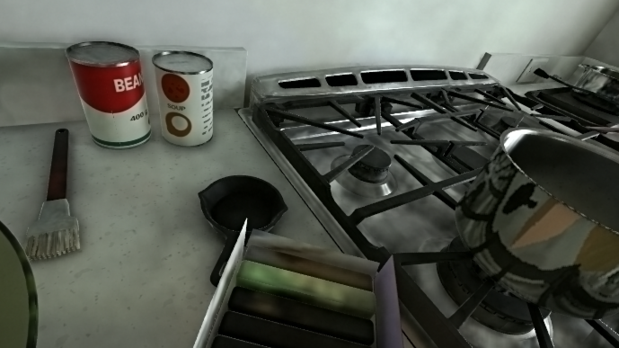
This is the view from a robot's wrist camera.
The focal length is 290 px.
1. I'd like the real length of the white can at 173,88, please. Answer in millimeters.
roughly 133 millimeters
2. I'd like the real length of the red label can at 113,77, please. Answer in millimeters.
roughly 137 millimeters
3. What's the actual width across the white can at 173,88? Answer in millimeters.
roughly 70 millimeters
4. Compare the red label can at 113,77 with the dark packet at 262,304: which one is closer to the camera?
the dark packet
